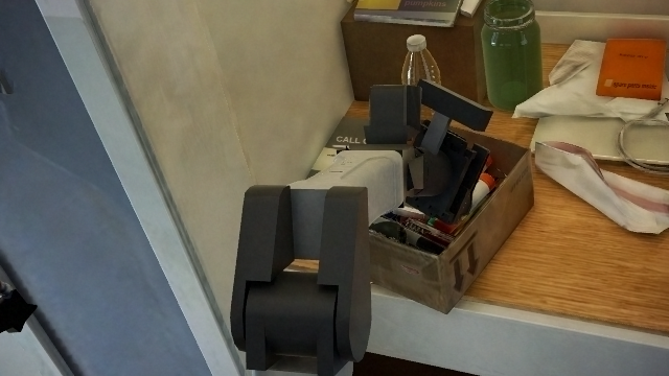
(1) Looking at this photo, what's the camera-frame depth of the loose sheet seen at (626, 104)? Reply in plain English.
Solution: The loose sheet seen at (626, 104) sits about 1.22 meters away.
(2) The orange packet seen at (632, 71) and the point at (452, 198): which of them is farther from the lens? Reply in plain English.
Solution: The farther one is the orange packet seen at (632, 71).
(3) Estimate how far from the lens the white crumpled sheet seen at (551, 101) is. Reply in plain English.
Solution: Roughly 1.24 meters from the viewpoint.
